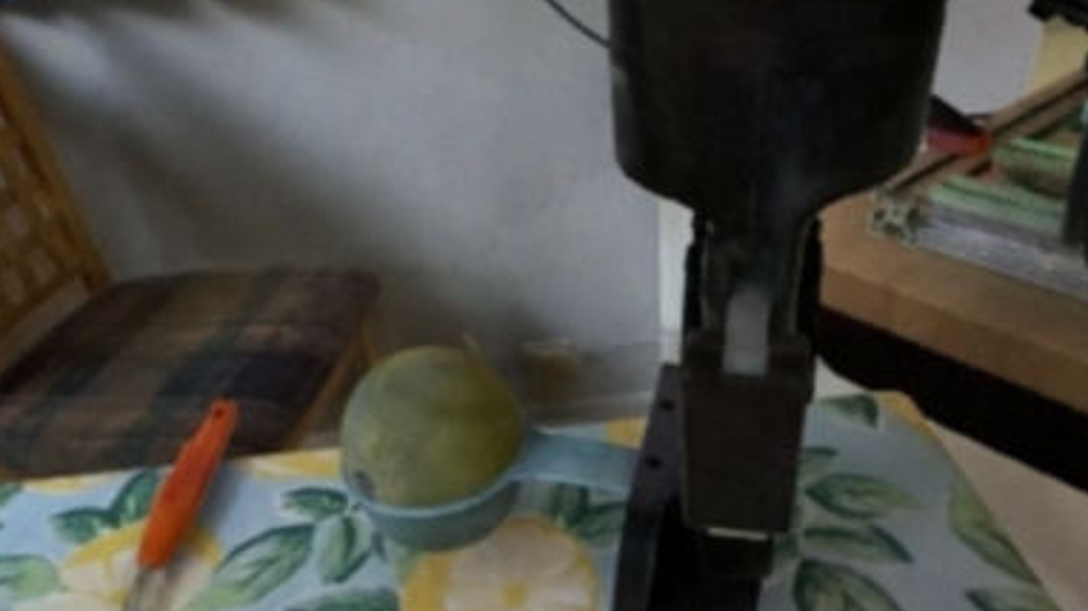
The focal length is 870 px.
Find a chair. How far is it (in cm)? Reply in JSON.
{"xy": [144, 395], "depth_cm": 100.4}
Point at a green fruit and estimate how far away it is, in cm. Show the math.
Location: (409, 423)
Opposite edges: (340, 426), (524, 426)
Size in the image = 524 - 340 = 184 px
Real size ≈ 6.4 cm
Distance = focal length * real size / size in the image = 870 * 6.4 / 184 = 30.3 cm
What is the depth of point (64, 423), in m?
0.985
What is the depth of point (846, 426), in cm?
38.2
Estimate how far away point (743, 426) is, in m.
0.194
